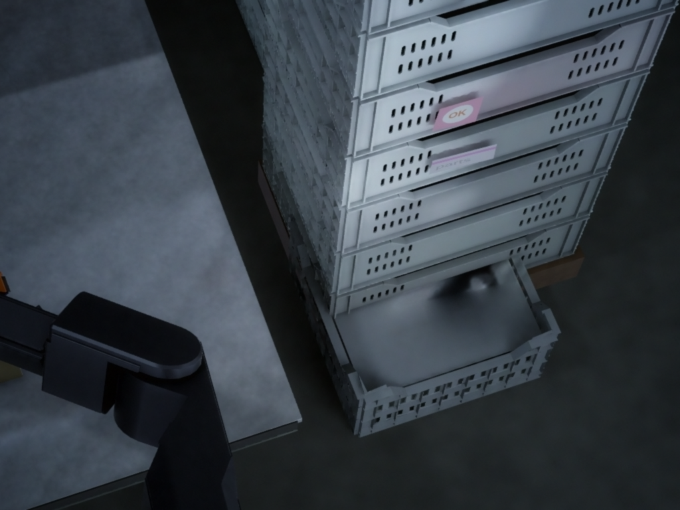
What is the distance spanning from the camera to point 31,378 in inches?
88.06

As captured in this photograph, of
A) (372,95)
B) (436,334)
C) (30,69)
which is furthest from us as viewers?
(436,334)

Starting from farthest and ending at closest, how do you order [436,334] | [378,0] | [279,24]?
[436,334]
[279,24]
[378,0]

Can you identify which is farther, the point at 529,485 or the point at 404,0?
the point at 529,485

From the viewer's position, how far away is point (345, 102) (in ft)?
7.61

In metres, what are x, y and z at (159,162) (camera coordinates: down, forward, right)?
(-0.134, 2.389, -0.261)

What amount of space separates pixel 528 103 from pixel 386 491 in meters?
0.84

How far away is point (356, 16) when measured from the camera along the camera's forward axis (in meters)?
2.12

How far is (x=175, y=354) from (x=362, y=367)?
3.660 ft

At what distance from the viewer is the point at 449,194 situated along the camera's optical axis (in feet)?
8.74

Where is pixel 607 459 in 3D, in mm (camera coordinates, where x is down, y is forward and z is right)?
(373, 3009, 486)

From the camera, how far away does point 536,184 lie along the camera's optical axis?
275.4 centimetres

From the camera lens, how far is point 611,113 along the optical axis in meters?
2.62

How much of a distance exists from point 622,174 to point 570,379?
0.45m

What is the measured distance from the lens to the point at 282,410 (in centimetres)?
223.4

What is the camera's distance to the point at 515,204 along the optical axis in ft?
9.17

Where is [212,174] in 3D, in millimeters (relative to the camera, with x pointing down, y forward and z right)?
(-157, 3223, -249)

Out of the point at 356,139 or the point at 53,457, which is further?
the point at 356,139

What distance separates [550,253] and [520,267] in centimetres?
9.4

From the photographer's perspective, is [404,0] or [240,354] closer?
[404,0]

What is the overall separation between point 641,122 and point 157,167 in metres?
1.28

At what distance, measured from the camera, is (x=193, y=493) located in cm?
166.6

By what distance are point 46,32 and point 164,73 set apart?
190mm
